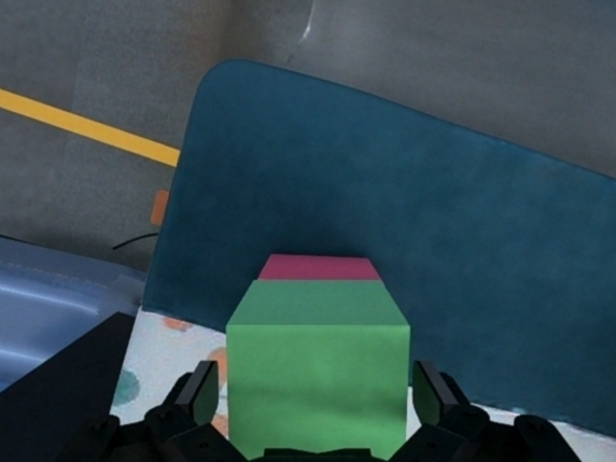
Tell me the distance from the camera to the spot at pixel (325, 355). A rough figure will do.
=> 0.16m
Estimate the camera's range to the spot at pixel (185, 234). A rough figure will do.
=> 0.29m
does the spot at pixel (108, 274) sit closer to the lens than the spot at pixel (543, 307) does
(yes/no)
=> no
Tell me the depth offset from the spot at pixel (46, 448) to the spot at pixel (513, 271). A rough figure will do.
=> -0.13m
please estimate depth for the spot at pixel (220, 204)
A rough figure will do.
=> 0.29m
